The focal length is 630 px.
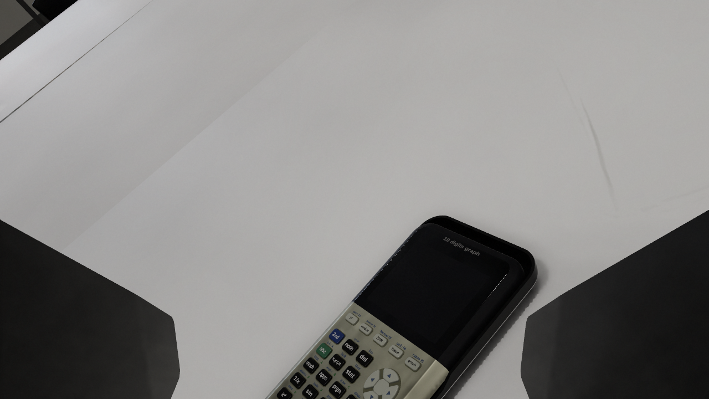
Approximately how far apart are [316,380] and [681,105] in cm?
25.7

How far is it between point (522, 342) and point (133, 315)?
0.839ft

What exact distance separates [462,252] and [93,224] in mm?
479

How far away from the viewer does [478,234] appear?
0.36 metres

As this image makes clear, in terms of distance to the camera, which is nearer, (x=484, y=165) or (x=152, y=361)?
(x=152, y=361)

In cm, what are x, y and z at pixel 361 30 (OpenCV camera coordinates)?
(0.8, -17.8, 65.9)

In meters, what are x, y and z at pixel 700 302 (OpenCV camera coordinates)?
(0.030, 0.009, 0.054)

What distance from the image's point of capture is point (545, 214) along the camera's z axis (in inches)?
14.01

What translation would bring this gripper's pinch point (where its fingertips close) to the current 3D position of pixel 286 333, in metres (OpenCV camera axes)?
(-0.043, 0.062, 0.296)

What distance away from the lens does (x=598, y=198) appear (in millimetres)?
344

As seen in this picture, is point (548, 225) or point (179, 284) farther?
point (179, 284)

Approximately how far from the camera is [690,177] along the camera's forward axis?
32.2cm

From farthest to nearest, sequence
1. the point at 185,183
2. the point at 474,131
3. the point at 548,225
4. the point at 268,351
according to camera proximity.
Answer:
the point at 185,183 → the point at 474,131 → the point at 268,351 → the point at 548,225

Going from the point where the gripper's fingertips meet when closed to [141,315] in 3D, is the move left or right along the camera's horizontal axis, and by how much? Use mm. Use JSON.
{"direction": "left", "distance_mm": 29}

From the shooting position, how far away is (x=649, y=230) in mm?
313

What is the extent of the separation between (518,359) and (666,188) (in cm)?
12.0

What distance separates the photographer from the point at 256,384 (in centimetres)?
38.4

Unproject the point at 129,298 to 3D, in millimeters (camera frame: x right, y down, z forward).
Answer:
(-30, 13, 83)

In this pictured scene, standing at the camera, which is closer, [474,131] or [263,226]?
[474,131]

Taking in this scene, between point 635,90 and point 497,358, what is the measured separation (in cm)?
19.4

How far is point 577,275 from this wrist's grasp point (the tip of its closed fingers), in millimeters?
242

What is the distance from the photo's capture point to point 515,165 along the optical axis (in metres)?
0.40

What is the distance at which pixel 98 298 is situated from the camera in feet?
0.24

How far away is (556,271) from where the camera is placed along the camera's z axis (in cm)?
32.5

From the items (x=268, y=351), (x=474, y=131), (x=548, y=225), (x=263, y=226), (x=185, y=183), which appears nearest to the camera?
(x=548, y=225)

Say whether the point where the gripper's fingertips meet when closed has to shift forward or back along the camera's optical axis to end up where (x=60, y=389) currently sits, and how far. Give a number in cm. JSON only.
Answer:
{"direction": "back", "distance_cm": 3.9}

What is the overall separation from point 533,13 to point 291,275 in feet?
0.94
